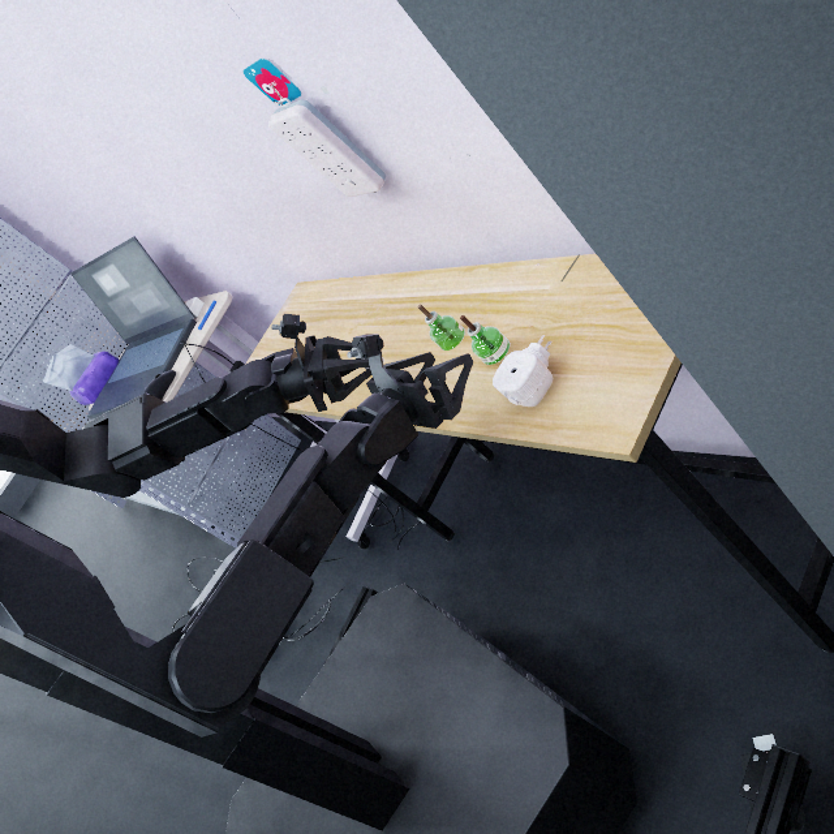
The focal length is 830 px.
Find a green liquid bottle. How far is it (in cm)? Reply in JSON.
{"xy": [441, 334], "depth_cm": 122.5}
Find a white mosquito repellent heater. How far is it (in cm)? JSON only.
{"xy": [528, 364], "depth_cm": 103.2}
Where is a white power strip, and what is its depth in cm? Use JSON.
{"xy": [340, 162], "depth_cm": 122.6}
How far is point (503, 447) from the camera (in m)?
2.086
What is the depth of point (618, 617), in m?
1.599
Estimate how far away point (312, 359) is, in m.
1.173
